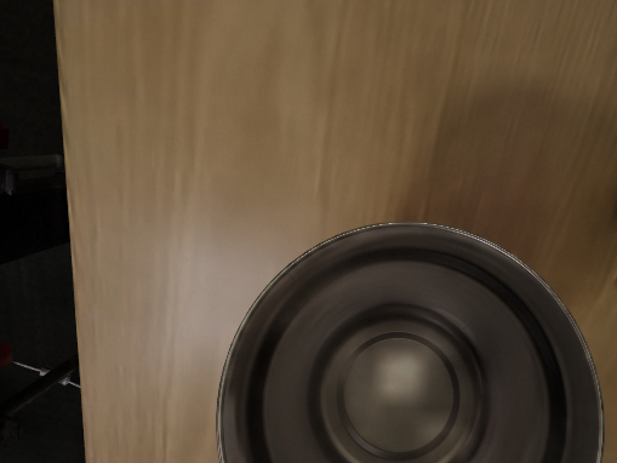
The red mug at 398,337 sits 0.165m from the camera.
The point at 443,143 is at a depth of 0.176m.
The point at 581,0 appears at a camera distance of 0.152m.
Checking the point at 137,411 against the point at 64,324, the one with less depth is the point at 137,411.
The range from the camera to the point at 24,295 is 1.192m.
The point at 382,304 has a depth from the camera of 0.166m.
